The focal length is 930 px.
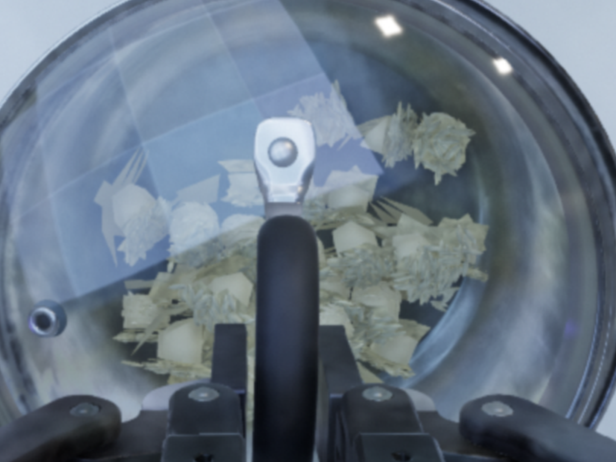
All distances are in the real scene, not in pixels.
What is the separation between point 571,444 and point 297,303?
56 millimetres

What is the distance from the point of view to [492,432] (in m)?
0.15

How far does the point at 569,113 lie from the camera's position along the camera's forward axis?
0.800 ft

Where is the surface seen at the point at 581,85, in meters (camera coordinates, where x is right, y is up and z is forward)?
(0.096, 0.051, 0.338)

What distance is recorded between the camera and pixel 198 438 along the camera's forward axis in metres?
0.13

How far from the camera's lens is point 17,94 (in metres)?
0.21

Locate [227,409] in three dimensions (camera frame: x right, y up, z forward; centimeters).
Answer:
(-1.3, -2.9, 14.9)

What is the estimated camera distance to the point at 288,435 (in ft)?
0.58

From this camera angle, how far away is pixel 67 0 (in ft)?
1.06

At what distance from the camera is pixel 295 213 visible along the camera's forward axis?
203 mm

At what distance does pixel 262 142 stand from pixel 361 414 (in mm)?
77

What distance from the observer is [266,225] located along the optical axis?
18.4 centimetres

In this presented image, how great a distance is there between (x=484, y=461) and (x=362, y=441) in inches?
1.08

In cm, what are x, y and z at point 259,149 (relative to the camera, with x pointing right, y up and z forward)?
(-1.1, 1.8, 20.6)

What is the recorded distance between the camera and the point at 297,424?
17.6 cm
